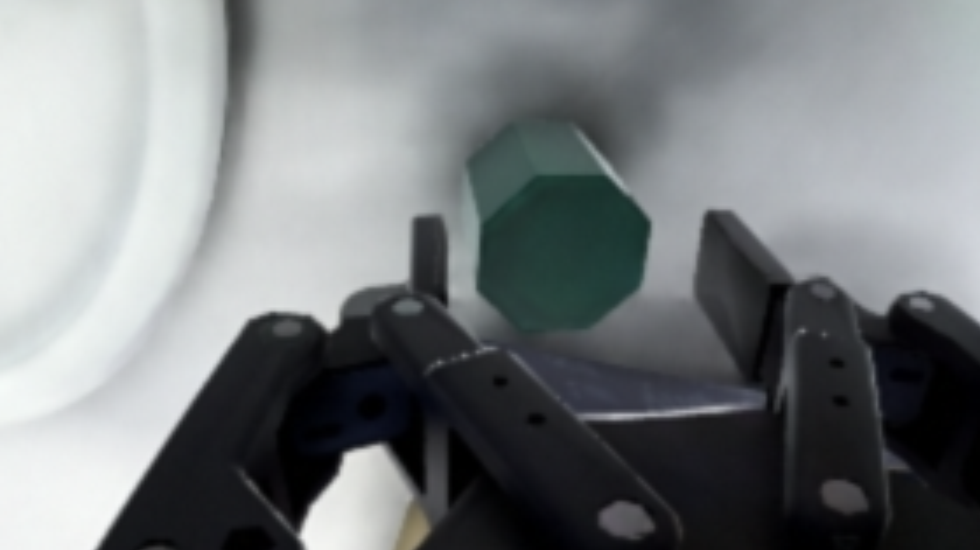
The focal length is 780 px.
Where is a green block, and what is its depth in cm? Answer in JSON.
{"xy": [568, 253], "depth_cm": 16.6}
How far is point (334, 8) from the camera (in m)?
0.18
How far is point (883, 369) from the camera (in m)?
0.12
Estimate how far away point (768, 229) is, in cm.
21.2
